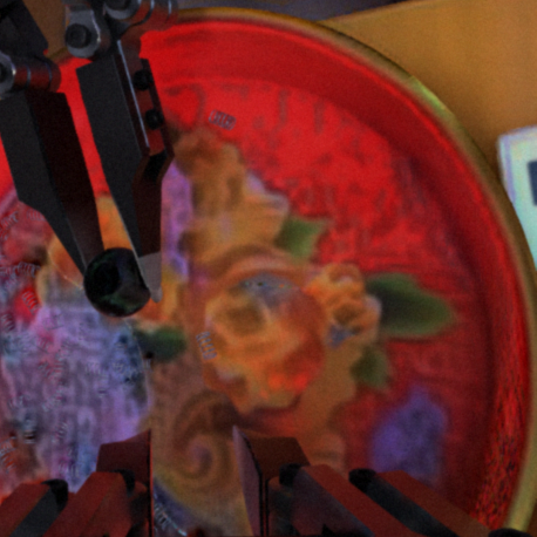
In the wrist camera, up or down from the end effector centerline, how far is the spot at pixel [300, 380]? 10 millimeters up.
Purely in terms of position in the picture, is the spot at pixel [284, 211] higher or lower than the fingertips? Higher.
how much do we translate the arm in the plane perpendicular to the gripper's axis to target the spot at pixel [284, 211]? 31 millimeters to the right and 59 millimeters up.
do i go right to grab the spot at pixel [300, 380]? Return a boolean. True
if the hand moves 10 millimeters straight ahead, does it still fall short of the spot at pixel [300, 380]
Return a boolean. True
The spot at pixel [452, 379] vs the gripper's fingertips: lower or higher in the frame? Higher.
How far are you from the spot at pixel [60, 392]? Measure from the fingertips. Roughly 73 millimeters.
